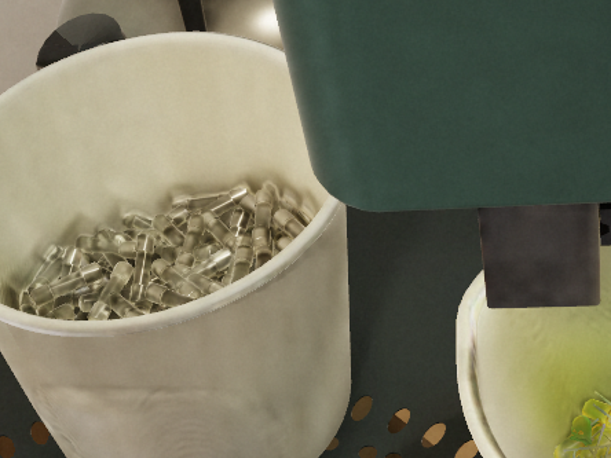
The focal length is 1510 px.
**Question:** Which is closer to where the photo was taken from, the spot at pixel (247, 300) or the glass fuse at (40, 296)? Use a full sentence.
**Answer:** Between the spot at pixel (247, 300) and the glass fuse at (40, 296), the one that comes first in depth is the spot at pixel (247, 300).

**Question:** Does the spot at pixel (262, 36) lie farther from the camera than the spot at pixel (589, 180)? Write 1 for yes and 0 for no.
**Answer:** 1

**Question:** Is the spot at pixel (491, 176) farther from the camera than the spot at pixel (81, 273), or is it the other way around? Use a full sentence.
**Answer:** Comparing how far the spot at pixel (491, 176) and the spot at pixel (81, 273) are from the camera, the farther is the spot at pixel (81, 273).

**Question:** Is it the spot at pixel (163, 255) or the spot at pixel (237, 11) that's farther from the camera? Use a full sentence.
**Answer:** Ranking the spot at pixel (163, 255) and the spot at pixel (237, 11) by depth, the farther comes out as the spot at pixel (237, 11).

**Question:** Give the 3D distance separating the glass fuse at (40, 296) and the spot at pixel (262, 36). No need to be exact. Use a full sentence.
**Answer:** Between the glass fuse at (40, 296) and the spot at pixel (262, 36), the distance is 13 inches.

